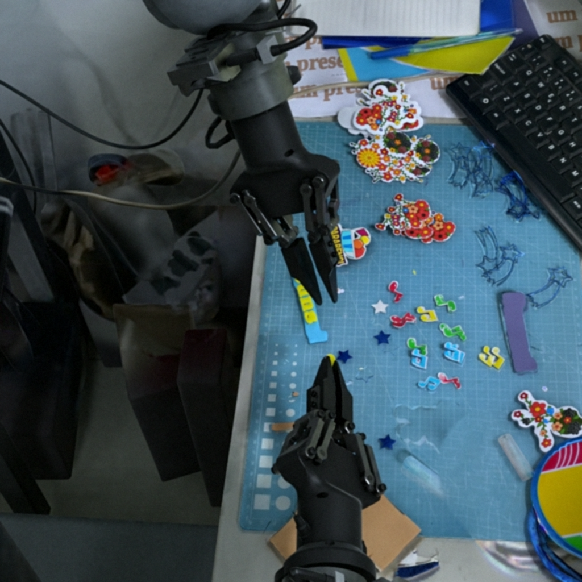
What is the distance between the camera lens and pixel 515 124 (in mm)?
1184

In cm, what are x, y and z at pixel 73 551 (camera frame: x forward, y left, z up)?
(149.4, 27.8, -33.2)

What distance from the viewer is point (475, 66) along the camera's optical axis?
4.011 feet

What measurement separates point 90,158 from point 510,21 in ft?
2.462

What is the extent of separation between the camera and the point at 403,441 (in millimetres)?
1017

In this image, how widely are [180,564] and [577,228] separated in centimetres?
68.2

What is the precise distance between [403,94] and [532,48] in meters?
0.142

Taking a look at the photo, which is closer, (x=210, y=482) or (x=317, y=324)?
(x=317, y=324)

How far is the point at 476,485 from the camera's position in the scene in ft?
3.251

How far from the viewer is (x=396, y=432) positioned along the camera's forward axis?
1.023 metres

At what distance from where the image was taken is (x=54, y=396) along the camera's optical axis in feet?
5.686

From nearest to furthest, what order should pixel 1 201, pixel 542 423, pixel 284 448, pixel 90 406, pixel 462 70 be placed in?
pixel 284 448
pixel 542 423
pixel 462 70
pixel 1 201
pixel 90 406

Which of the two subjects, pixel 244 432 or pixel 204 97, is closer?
pixel 244 432

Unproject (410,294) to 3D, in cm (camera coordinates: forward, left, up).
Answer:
(110.0, -11.2, -0.3)

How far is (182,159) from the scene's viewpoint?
1871 mm

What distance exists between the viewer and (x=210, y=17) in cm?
85.2

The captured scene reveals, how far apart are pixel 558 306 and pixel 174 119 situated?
869 millimetres
